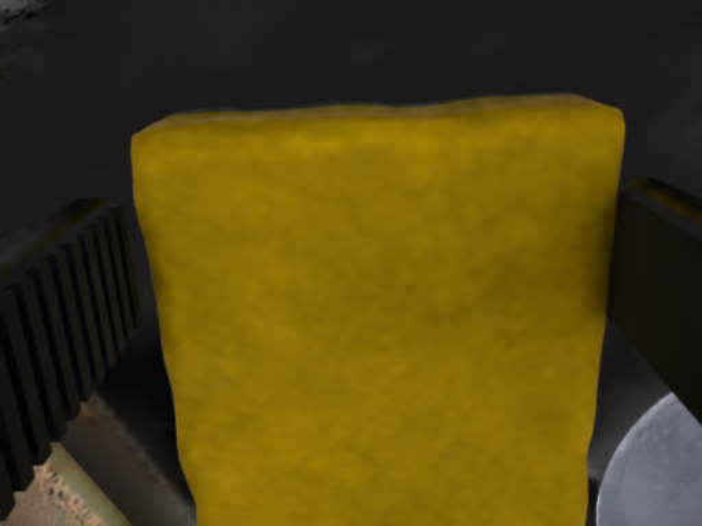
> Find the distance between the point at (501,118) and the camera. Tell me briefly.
Maybe 8.9 cm.
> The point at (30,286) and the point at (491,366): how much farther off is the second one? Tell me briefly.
Around 3.4 cm deeper.
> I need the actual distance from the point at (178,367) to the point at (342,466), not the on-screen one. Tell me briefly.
The distance is about 3.3 cm.
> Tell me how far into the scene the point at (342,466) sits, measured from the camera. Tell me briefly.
10.9 cm or so.
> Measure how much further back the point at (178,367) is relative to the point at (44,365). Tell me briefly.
Approximately 3.1 cm.
